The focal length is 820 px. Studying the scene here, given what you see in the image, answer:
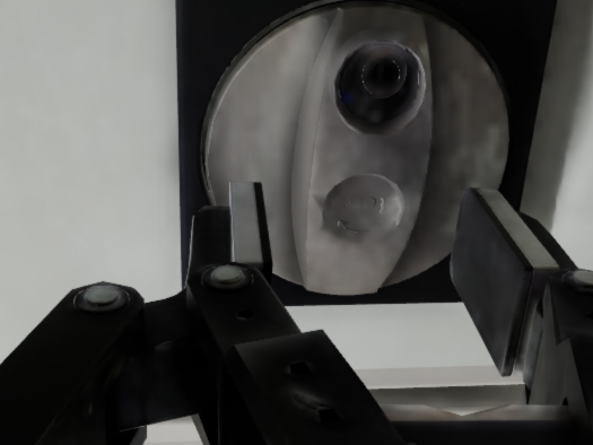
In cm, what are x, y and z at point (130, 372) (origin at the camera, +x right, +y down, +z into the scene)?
(-2.3, 2.1, 11.5)

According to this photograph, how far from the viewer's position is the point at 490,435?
0.098 meters

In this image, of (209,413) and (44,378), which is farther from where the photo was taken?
(209,413)

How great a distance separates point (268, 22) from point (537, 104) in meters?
0.068

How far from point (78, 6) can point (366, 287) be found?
0.318 feet

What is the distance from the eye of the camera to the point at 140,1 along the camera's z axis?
18.2 centimetres

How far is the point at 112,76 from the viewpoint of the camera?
0.188 m

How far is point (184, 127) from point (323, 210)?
3.8 centimetres

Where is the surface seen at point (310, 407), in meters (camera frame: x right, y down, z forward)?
(0.001, 0.020, 0.089)

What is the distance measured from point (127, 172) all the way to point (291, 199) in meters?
0.041

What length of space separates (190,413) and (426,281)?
107mm

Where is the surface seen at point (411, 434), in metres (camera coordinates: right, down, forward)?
(0.014, 0.025, 0.098)

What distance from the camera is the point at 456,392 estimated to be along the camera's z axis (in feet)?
0.821

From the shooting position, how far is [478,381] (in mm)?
240

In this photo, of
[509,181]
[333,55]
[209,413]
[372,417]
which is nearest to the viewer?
[372,417]

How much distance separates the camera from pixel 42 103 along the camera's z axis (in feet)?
0.620

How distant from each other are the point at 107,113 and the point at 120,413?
93 mm

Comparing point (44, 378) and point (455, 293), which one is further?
point (455, 293)

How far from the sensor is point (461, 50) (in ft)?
0.616

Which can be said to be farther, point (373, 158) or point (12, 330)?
point (12, 330)

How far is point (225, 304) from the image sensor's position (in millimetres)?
117

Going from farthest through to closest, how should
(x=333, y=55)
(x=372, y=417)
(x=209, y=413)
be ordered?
(x=333, y=55) > (x=209, y=413) > (x=372, y=417)

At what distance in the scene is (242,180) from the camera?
196mm
